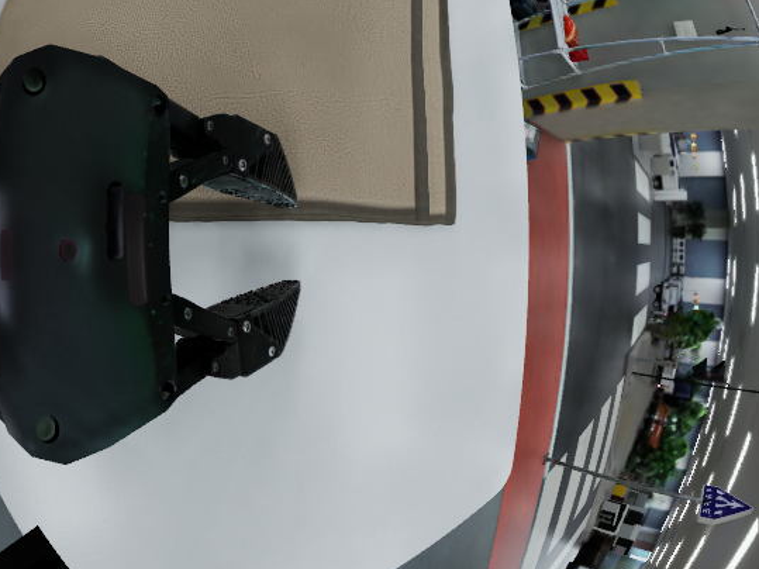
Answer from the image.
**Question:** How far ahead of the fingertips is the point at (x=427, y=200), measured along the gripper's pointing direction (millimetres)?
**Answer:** About 128 mm.

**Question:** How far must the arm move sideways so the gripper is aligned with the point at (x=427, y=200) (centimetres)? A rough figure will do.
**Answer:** Right: 7 cm.

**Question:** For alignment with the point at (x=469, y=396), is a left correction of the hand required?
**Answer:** No.

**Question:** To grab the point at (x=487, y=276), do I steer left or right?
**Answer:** Right.

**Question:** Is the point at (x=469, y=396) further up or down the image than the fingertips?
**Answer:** Down.

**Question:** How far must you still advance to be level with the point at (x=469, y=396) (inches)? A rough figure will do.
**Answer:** About 8 in.

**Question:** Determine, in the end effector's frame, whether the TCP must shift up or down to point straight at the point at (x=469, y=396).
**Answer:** Down.

